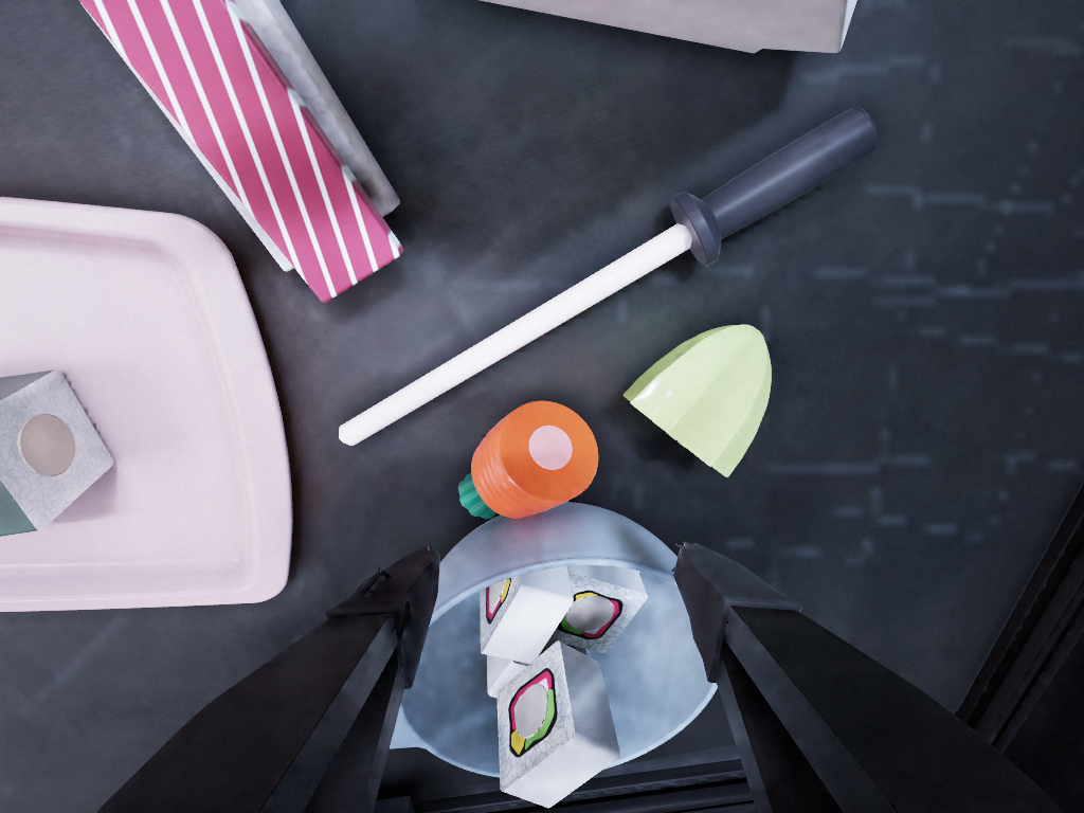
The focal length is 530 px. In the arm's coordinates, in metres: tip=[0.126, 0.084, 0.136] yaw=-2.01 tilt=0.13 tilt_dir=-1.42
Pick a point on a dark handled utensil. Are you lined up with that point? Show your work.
Dark handled utensil: at (745, 209)
Where the gripper would land: (538, 454)
Offset right in the picture ≈ 0.061 m
Offset up in the picture ≈ 0.076 m
Picture right, in the arm's axes = (cos(yaw), sin(yaw)) = (cos(-2.01), sin(-2.01)) = (-0.425, -0.905)
Picture up, in the arm's axes = (-sin(yaw), cos(yaw)) = (0.905, -0.425)
Move = offset right * picture right + offset up * picture up = 0.061 * (-0.425, -0.905) + 0.076 * (0.905, -0.425) = (0.043, -0.088) m
New position = tip + move = (0.126, 0.084) + (0.043, -0.088) = (0.169, -0.004) m
Length of the move = sqrt(0.043^2 + (-0.088)^2) = 0.098 m
Lined up (within 0.02 m)? 0.098 >= 0.02, so no
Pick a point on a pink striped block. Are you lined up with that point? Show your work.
Pink striped block: at (276, 156)
Where the gripper would land: (538, 454)
Offset right in the picture ≈ -0.063 m
Offset up in the picture ≈ 0.091 m
Picture right, in the arm's axes = (cos(yaw), sin(yaw)) = (cos(-2.01), sin(-2.01)) = (-0.425, -0.905)
Picture up, in the arm's axes = (-sin(yaw), cos(yaw)) = (0.905, -0.425)
Move = offset right * picture right + offset up * picture up = -0.063 * (-0.425, -0.905) + 0.091 * (0.905, -0.425) = (0.109, 0.018) m
New position = tip + move = (0.126, 0.084) + (0.109, 0.018) = (0.235, 0.102) m
Length of the move = sqrt(0.109^2 + 0.018^2) = 0.110 m
Lined up (within 0.02 m)? 0.110 >= 0.02, so no
